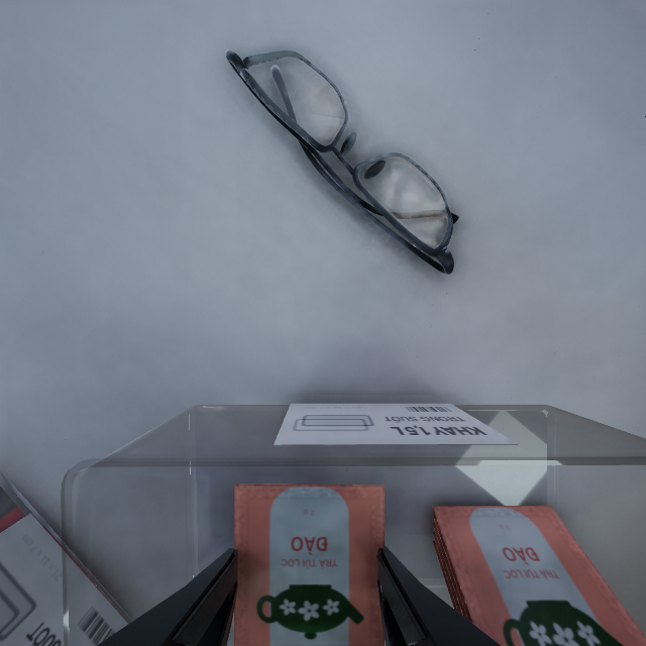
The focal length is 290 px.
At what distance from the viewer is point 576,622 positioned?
11.5cm

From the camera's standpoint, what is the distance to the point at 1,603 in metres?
0.125

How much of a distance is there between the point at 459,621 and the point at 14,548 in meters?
0.198

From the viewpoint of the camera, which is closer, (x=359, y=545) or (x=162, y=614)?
(x=162, y=614)

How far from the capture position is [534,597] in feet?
0.398

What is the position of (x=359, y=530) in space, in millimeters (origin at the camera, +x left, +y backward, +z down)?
(-16, -124, 89)

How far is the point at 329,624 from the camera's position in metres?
0.124

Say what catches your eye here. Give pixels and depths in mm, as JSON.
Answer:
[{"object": "black glasses", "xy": [296, 81], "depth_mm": 141}]

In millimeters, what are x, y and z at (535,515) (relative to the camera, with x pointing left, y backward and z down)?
(-113, -154, 102)

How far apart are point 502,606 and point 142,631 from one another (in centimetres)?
13.4

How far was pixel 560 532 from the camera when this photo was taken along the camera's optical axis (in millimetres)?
146

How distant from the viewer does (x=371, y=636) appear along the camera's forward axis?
125 mm

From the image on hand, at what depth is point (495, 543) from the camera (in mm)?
141

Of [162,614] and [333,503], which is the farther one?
[333,503]

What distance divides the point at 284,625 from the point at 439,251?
0.178 meters

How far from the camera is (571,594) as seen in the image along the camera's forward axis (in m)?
0.123

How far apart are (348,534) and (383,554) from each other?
1.5 cm
